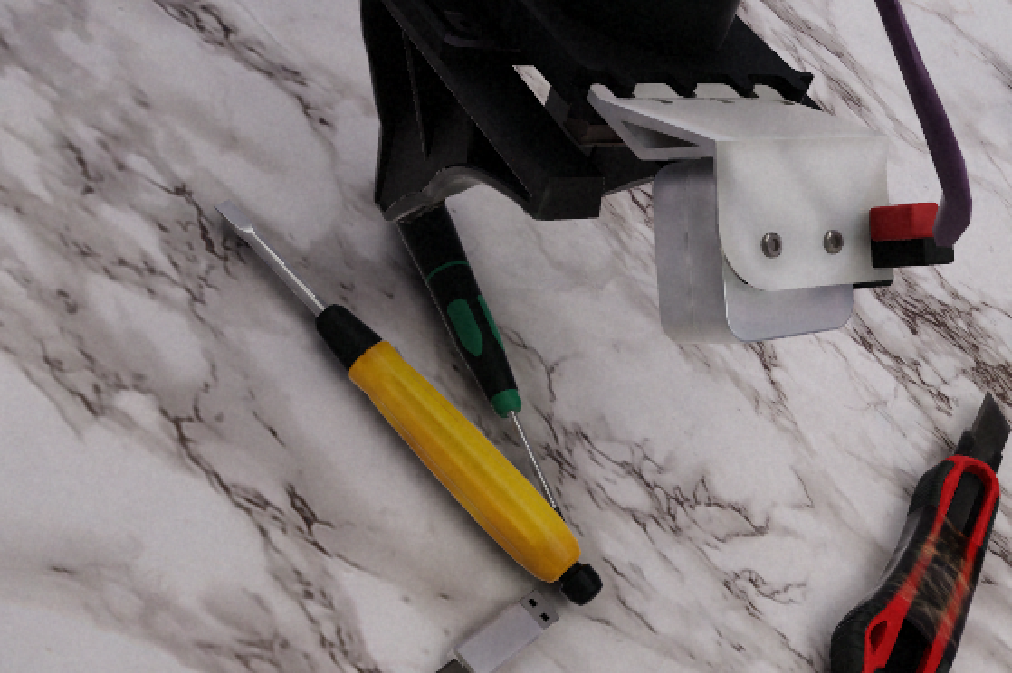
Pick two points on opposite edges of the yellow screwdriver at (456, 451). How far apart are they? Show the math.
Physical size ≈ 17.0 cm
Edges: (224, 202), (592, 598)
Size in pixels = √((592 - 224)² + (598 - 202)²) = 541 px
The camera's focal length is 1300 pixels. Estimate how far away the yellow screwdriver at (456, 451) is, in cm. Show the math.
Depth = focal length · physical size / size in pixels = 1300 · 17.0 / 541 = 40.9 cm
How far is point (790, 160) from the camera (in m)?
0.29
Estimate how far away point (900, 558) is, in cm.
47.2
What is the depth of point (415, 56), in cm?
35.6
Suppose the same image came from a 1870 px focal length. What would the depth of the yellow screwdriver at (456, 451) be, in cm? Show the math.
Depth = focal length · physical size / size in pixels = 1870 · 17.0 / 541 = 58.8 cm
